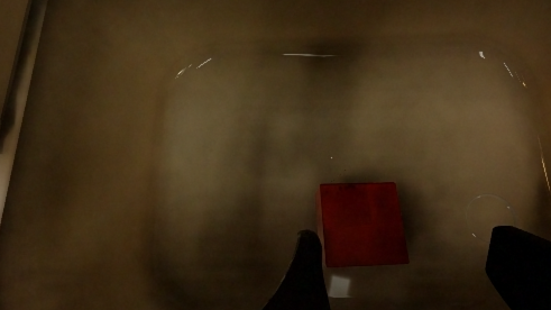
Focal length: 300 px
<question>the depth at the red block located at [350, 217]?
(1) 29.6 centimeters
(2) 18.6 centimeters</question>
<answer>2</answer>
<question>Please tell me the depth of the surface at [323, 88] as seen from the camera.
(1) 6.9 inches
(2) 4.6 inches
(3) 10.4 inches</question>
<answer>3</answer>
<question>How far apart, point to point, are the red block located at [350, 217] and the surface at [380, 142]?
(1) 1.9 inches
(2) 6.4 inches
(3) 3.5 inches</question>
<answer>3</answer>
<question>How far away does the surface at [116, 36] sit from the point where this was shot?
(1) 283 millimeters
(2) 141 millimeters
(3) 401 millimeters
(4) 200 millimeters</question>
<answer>4</answer>
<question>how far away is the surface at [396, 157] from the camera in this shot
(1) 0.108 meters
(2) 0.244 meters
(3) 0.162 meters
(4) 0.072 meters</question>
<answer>2</answer>
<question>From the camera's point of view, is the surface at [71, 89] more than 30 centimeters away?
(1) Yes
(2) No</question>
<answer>2</answer>
